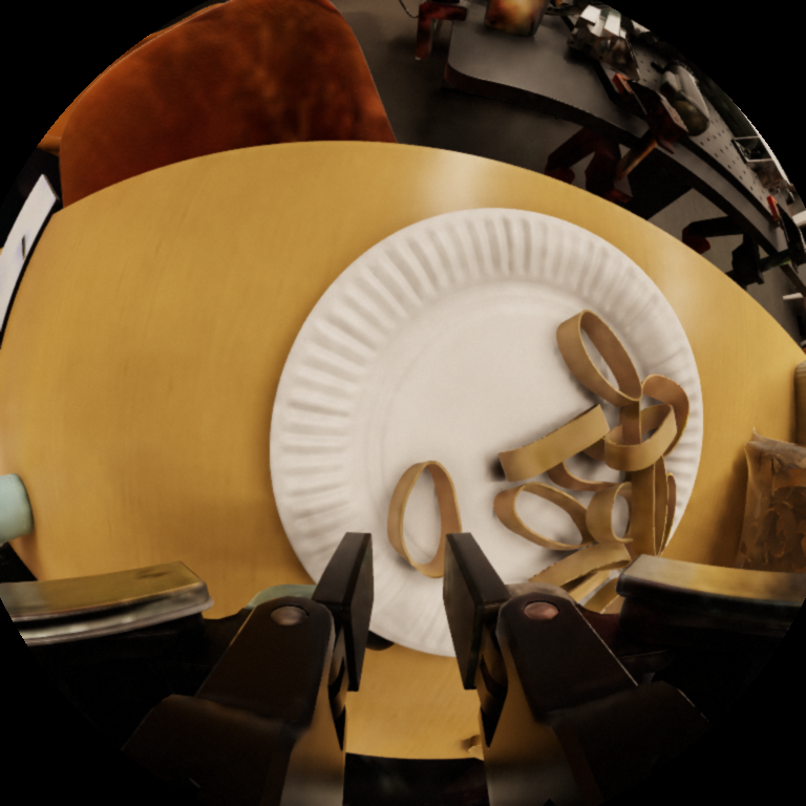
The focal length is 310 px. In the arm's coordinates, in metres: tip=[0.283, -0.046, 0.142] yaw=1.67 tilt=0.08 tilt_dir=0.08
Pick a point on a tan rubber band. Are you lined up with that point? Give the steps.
Tan rubber band: at (445, 494)
Where the gripper would land: (407, 501)
Error right in the picture ≈ 0.016 m
Error up in the picture ≈ 0.004 m
Picture right, in the arm's axes = (cos(yaw), sin(yaw)) = (cos(1.67), sin(1.67)) = (-0.099, 0.995)
Picture up, in the arm's axes = (-sin(yaw), cos(yaw)) = (-0.995, -0.099)
Move = error right * picture right + error up * picture up = 0.016 * (-0.099, 0.995) + 0.004 * (-0.995, -0.099) = (-0.006, 0.016) m
Target = tip + move = (0.283, -0.046) + (-0.006, 0.016) = (0.277, -0.030) m
Length of the move = sqrt((-0.006)^2 + 0.016^2) = 0.017 m
Lined up (within 0.02 m)? 0.017 < 0.02, so yes
